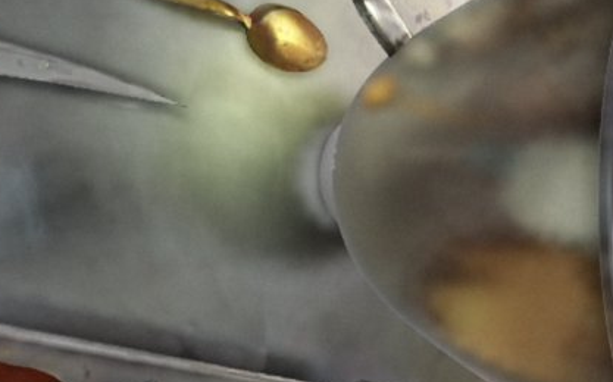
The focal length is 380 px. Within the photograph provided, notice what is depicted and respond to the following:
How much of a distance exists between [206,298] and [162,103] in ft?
0.42

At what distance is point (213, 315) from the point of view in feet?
0.82

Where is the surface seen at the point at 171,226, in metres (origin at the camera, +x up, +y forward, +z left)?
(-0.022, 0.228, 0.088)

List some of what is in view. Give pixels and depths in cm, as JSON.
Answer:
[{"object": "gold spoon", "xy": [305, 49], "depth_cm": 27.5}]

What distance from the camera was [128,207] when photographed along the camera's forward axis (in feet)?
0.69

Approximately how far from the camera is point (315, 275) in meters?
0.30

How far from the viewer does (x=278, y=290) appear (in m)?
0.28

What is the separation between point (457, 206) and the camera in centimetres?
14.3

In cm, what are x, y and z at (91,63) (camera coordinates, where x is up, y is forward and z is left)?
(7.3, 19.1, 12.5)

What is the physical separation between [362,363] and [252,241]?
0.15m

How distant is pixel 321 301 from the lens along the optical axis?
0.995ft

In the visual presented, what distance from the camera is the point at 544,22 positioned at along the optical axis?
13.0 centimetres

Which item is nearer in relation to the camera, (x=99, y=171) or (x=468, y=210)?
(x=468, y=210)

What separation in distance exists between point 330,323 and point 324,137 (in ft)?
0.47

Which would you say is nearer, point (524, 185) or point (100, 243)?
point (524, 185)

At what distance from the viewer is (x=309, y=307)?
11.69 inches

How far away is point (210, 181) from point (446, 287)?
0.485ft

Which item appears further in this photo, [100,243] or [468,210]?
[100,243]
